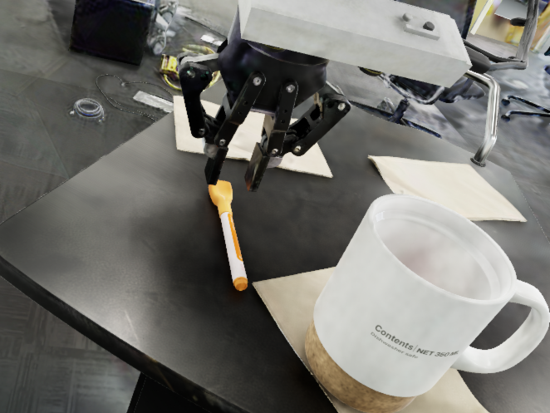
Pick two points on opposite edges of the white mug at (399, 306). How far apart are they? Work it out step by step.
Physical size ≈ 12.9 cm
Opposite edges: (334, 270), (508, 368)
Size in the image = √((508 - 334)² + (368 - 270)²) = 200 px
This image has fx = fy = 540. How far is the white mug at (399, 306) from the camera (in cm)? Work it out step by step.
Depth = focal length · physical size / size in the image = 540 · 12.9 / 200 = 34.8 cm
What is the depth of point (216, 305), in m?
0.375
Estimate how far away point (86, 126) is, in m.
2.293
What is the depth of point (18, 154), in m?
2.008
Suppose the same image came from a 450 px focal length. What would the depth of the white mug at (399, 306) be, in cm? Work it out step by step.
Depth = focal length · physical size / size in the image = 450 · 12.9 / 200 = 29.0 cm
